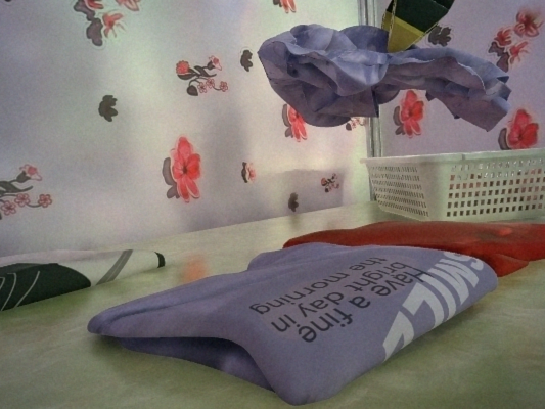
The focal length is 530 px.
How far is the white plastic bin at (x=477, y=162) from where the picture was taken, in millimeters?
747 millimetres
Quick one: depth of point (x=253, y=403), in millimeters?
251 millimetres
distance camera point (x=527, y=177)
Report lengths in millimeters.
765 millimetres
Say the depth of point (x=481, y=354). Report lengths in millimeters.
290 millimetres
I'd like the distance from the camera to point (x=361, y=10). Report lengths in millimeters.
1346 millimetres
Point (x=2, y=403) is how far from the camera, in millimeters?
272 millimetres
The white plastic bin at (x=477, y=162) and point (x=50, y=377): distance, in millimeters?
630 millimetres
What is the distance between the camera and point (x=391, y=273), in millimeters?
333 millimetres
